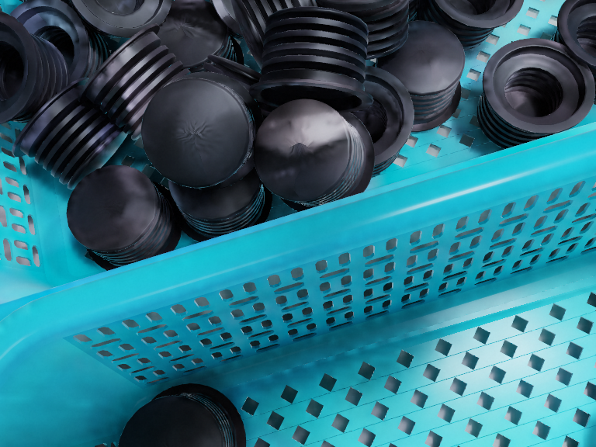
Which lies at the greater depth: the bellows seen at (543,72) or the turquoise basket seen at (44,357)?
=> bellows
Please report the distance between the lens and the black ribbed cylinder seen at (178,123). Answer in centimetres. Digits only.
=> 15.6
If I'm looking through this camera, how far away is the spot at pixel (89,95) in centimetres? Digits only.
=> 18.4
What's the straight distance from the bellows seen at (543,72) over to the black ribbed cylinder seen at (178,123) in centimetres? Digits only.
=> 13.4
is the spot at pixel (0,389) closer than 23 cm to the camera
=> yes
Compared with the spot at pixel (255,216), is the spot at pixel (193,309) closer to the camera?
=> yes
